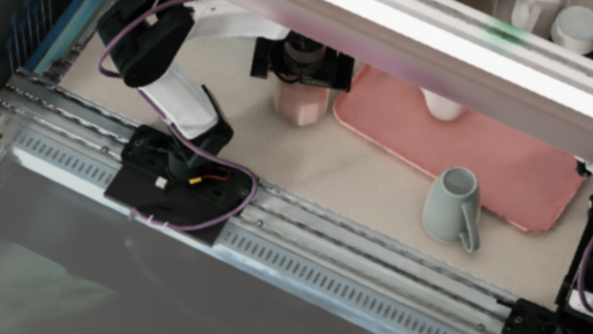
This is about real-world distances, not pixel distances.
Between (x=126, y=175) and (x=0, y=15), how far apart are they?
292 mm

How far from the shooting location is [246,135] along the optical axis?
8.967 feet

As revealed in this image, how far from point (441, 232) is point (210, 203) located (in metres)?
0.335

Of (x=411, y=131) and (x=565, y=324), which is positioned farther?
(x=411, y=131)

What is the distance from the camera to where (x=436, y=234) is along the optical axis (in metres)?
2.644

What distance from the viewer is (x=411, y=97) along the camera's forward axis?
9.140ft

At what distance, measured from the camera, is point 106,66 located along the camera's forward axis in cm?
278.6

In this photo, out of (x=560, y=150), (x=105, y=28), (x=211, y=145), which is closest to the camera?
(x=105, y=28)

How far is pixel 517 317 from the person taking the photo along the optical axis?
257.5cm

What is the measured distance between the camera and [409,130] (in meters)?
2.752

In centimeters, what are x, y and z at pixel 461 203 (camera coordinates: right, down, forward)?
(23.1, 5.1, 258.0)

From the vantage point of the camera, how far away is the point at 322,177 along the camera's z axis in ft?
8.860

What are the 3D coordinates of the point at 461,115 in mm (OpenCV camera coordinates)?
(249, -78, 2773)

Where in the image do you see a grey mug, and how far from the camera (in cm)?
(457, 208), 258.7 cm

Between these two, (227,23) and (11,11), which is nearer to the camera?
(227,23)

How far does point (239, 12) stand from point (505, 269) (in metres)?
0.571

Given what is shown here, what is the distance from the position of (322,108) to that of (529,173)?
1.057ft

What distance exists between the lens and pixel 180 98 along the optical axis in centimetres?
247.0
